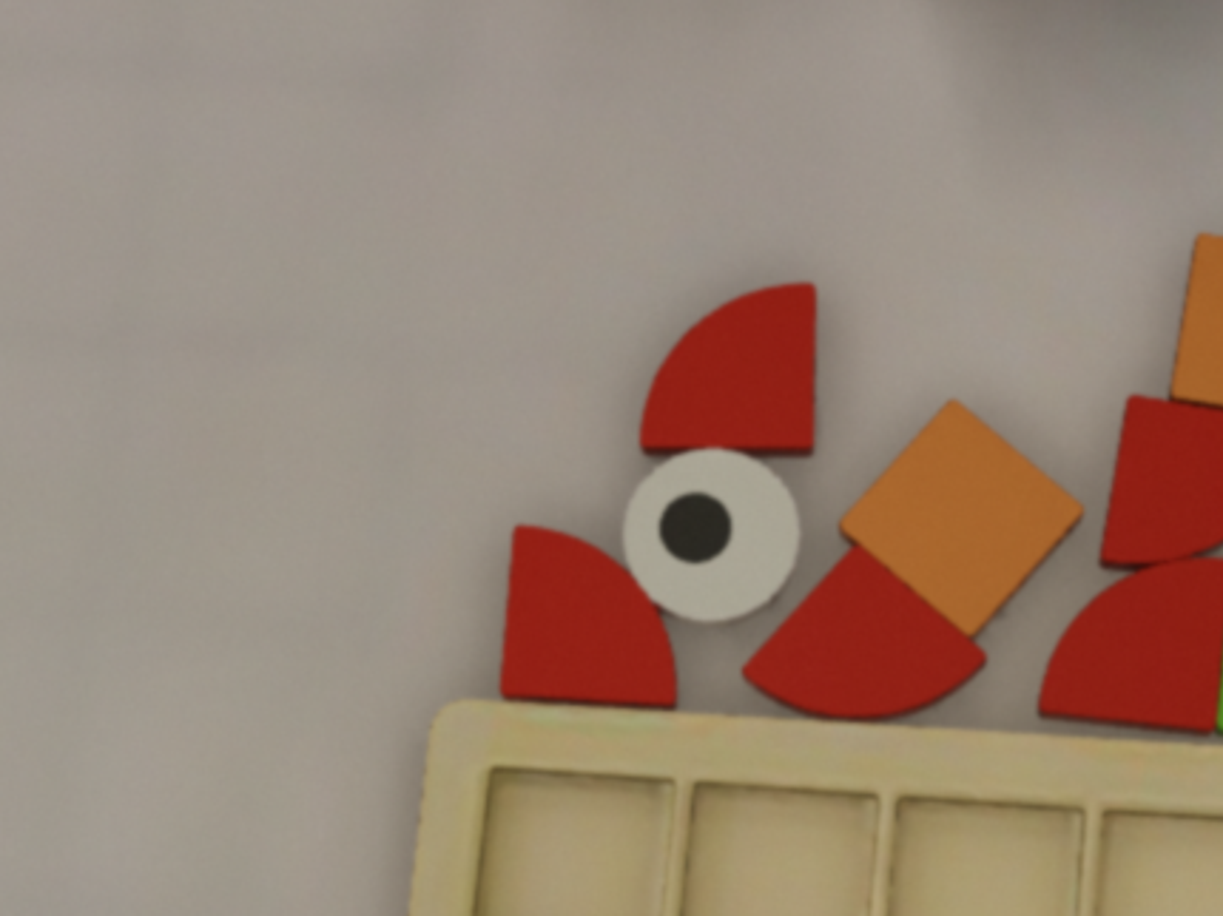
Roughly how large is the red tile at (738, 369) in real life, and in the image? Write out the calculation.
True size ≈ 2.2 cm
Opposite edges: (657, 369), (815, 369)
Size in pixels = 815 − 657 = 158 px
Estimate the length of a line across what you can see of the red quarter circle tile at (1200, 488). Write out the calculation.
True size ≈ 2.1 cm
Opposite edges: (1188, 557), (1214, 410)
Size in pixels = √((1214 − 1188)² + (557 − 410)²) = 149 px
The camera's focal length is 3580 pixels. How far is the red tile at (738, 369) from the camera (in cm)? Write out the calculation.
Distance = focal length × true size / size in pixels = 3580 × 2.2 / 158 = 49.8 cm
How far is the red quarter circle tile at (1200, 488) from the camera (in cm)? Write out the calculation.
Distance = focal length × true size / size in pixels = 3580 × 2.1 / 149 = 50.5 cm
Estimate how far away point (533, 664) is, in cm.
49.6
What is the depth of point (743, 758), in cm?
49.2
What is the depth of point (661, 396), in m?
0.51
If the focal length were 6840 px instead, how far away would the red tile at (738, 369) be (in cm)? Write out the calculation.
Distance = focal length × true size / size in pixels = 6840 × 2.2 / 158 = 95.2 cm
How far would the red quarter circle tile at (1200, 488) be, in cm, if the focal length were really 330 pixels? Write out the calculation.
Distance = focal length × true size / size in pixels = 330 × 2.1 / 149 = 4.7 cm
